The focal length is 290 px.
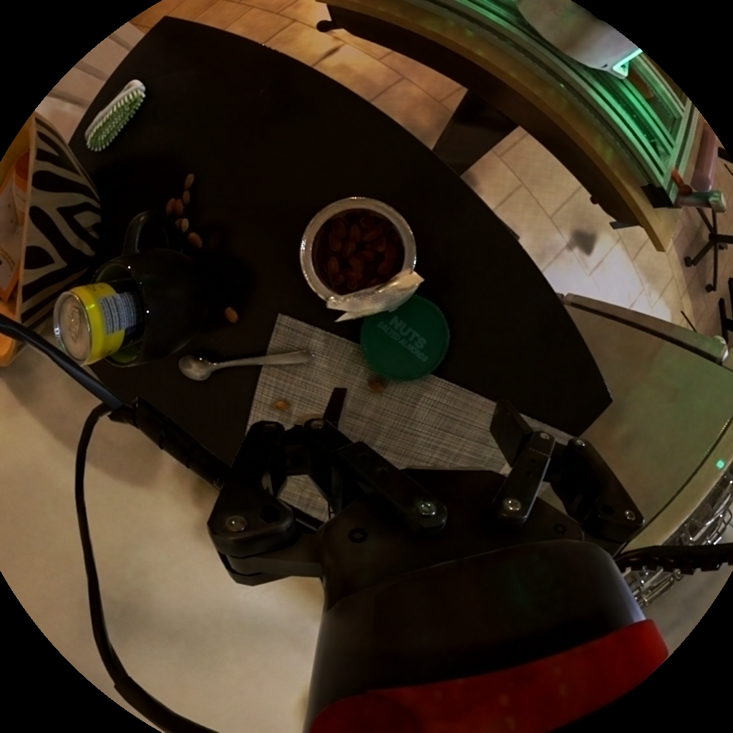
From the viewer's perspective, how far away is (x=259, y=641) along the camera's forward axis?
230 mm

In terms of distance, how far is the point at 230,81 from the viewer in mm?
182

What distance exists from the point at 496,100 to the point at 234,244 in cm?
39.5

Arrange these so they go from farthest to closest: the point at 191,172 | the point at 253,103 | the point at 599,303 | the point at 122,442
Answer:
the point at 599,303 → the point at 122,442 → the point at 191,172 → the point at 253,103

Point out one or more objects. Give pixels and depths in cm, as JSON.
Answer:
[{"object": "almonds", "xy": [330, 270], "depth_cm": 22.5}, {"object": "black mug", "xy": [170, 319], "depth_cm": 19.1}, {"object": "green plastic lid", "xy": [400, 353], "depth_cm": 28.1}, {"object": "opened food can", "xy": [356, 302], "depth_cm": 20.8}]

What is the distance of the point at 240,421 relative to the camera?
0.322m

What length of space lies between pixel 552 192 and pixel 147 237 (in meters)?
1.259

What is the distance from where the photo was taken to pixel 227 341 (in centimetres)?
28.8

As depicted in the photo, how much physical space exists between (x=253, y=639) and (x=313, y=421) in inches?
14.20

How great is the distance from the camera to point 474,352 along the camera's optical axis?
28.8 centimetres

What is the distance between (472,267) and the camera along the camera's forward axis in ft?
0.846

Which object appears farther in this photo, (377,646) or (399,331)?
(399,331)

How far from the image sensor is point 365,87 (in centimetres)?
71.1

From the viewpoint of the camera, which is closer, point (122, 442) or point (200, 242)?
point (200, 242)

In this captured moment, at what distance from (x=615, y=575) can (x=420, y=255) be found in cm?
26.9

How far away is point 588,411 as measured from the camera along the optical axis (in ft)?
1.024

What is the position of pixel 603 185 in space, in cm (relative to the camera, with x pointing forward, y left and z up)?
(25.6, -33.8, 25.9)

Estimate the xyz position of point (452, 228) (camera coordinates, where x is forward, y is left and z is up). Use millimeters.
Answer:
(246, -82, 131)
